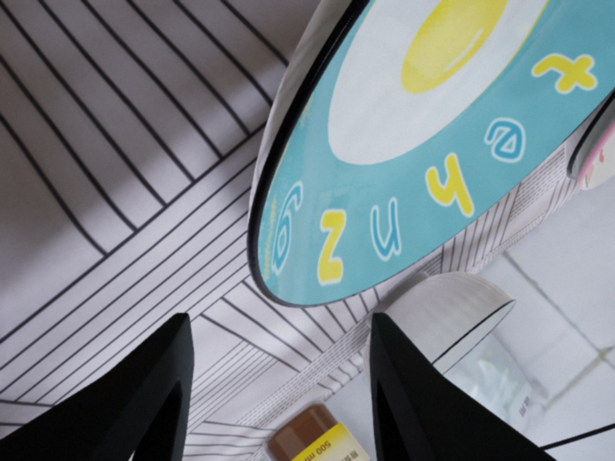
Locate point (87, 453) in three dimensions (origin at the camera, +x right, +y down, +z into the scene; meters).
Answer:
(-0.028, 0.029, 0.082)

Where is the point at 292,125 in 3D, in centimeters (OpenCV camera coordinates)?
(-0.3, -2.0, 11.8)

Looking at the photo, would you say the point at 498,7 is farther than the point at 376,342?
Yes

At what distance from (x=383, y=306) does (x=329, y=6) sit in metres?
0.327

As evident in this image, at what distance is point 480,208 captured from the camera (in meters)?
0.272

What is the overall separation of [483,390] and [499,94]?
337 millimetres

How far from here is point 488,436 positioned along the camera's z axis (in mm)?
86

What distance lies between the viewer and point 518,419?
54.6 centimetres

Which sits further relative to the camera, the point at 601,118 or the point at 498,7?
the point at 601,118

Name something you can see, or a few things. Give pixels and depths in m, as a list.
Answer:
- black cable (588, 433): 0.461 m

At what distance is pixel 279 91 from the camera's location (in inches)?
5.17

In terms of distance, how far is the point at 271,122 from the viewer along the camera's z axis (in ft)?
0.417

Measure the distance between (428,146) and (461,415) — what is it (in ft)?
0.550

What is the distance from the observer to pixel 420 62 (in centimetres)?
19.3

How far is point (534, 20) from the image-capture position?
0.225 meters

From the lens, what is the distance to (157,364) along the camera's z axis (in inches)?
4.37

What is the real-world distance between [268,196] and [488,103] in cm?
12.9

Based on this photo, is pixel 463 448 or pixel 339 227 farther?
pixel 339 227
